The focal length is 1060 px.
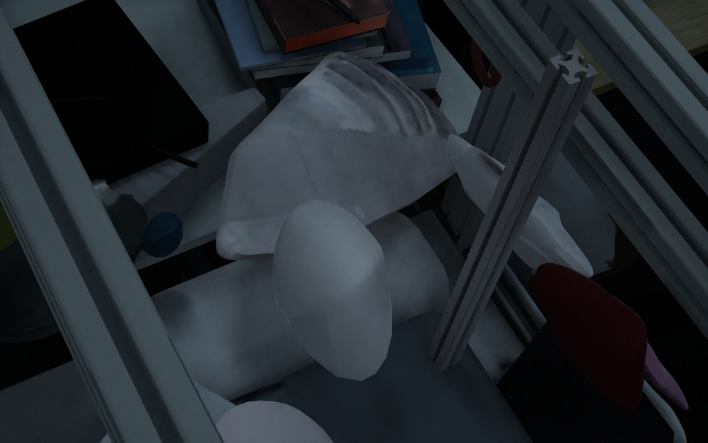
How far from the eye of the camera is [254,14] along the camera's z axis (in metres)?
1.320

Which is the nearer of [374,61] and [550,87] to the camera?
[550,87]

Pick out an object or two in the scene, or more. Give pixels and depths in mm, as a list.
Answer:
- stacked book [261,27]: 1310 mm

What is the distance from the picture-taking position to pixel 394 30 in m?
1.396

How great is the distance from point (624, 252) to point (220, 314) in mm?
1132

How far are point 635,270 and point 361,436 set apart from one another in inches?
49.17

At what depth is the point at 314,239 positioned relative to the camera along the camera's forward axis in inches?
38.59

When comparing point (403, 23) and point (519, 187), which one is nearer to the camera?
point (519, 187)

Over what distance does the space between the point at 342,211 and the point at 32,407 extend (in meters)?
0.566

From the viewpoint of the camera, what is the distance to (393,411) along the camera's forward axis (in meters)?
1.119

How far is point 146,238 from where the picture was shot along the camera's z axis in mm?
1126

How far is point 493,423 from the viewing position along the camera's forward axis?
3.700 ft

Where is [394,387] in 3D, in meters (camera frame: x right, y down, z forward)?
(0.043, 0.177, 1.133)

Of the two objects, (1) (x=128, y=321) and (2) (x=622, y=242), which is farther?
(2) (x=622, y=242)

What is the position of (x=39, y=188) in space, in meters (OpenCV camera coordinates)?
(-0.166, -0.017, 0.560)

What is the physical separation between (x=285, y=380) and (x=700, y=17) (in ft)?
2.780

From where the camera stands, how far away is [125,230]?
1.143 metres

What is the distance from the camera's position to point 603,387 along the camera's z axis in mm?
1049
